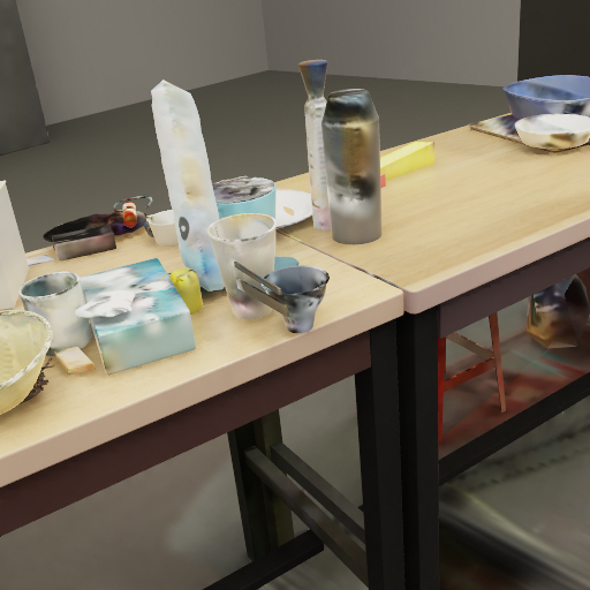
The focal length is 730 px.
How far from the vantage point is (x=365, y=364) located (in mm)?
1079

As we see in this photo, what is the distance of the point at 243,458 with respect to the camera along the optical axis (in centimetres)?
171.6

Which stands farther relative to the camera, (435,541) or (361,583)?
(361,583)

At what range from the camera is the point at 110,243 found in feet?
4.265

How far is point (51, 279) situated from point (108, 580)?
45.29 inches

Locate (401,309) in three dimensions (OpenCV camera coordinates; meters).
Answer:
(0.155, 0.021, 1.064)

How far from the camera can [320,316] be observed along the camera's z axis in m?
1.013

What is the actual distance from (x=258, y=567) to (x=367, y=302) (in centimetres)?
67.8

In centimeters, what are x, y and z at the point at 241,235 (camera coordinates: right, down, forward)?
(-7.6, -8.4, 103.5)

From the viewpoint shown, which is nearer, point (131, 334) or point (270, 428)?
point (131, 334)

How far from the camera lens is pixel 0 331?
3.101 feet

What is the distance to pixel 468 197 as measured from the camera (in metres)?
1.370

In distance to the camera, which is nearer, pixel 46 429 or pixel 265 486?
pixel 46 429

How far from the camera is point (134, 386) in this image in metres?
0.894

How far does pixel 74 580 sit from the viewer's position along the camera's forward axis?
1.878 metres

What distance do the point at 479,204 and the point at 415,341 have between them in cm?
36.8

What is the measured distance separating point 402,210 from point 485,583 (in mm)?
974

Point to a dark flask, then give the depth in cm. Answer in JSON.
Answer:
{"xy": [349, 181], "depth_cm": 116.7}
